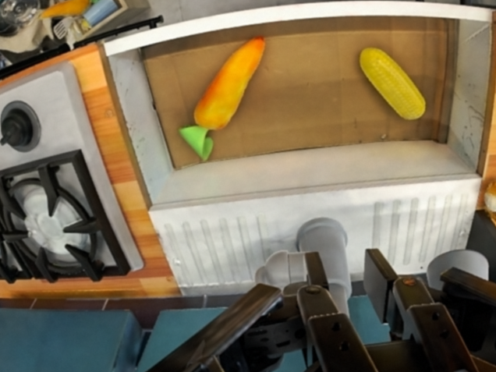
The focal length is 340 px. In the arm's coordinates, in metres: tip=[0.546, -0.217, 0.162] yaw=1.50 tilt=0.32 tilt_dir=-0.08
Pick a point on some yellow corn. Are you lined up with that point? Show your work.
Yellow corn: at (398, 96)
Where the gripper would land: (306, 119)
Gap right in the picture ~ 0.092 m
Gap up in the picture ~ 0.035 m
Picture right, in the arm's axes = (cos(yaw), sin(yaw)) = (cos(1.50), sin(1.50)) = (0.071, 0.997)
Picture up, in the arm's axes = (-sin(yaw), cos(yaw)) = (-0.997, 0.071)
Move = gap right * picture right + gap up * picture up = 0.092 * (0.071, 0.997) + 0.035 * (-0.997, 0.071) = (-0.028, 0.094) m
New position = tip + move = (0.546, -0.217) + (-0.028, 0.094) = (0.518, -0.123) m
Distance to move = sqrt((-0.028)**2 + 0.094**2) = 0.098 m
Lined up (within 0.02 m)? 0.098 >= 0.02, so no
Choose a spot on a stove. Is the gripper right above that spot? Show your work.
Stove: at (3, 199)
Where the gripper would land: (306, 119)
Gap right in the picture ~ -0.296 m
Gap up in the picture ~ 0.001 m
Picture right, in the arm's axes = (cos(yaw), sin(yaw)) = (cos(1.50), sin(1.50)) = (0.071, 0.997)
Picture up, in the arm's axes = (-sin(yaw), cos(yaw)) = (-0.997, 0.071)
Move = gap right * picture right + gap up * picture up = -0.296 * (0.071, 0.997) + 0.001 * (-0.997, 0.071) = (-0.022, -0.295) m
New position = tip + move = (0.546, -0.217) + (-0.022, -0.295) = (0.524, -0.512) m
Distance to move = sqrt((-0.022)**2 + (-0.295)**2) = 0.296 m
Lined up (within 0.02 m)? 0.296 >= 0.02, so no
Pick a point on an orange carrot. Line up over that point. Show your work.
Orange carrot: at (220, 104)
Where the gripper would land: (306, 119)
Gap right in the picture ~ -0.084 m
Gap up in the picture ~ 0.033 m
Picture right, in the arm's axes = (cos(yaw), sin(yaw)) = (cos(1.50), sin(1.50)) = (0.071, 0.997)
Picture up, in the arm's axes = (-sin(yaw), cos(yaw)) = (-0.997, 0.071)
Move = gap right * picture right + gap up * picture up = -0.084 * (0.071, 0.997) + 0.033 * (-0.997, 0.071) = (-0.039, -0.081) m
New position = tip + move = (0.546, -0.217) + (-0.039, -0.081) = (0.507, -0.298) m
Distance to move = sqrt((-0.039)**2 + (-0.081)**2) = 0.090 m
Lined up before moving (within 0.02 m)? 0.090 >= 0.02, so no
